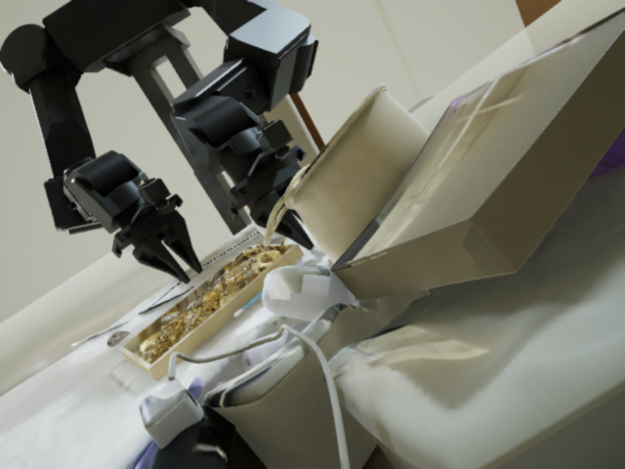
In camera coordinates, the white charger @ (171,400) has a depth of 0.28 m.
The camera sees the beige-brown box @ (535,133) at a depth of 0.23 m.
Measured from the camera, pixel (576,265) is 0.25 m away.
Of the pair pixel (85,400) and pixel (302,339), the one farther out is pixel (85,400).
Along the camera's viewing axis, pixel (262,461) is 0.30 m out.
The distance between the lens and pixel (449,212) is 0.24 m.
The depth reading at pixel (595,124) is 0.24 m.
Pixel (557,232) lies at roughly 0.30 m from the camera.
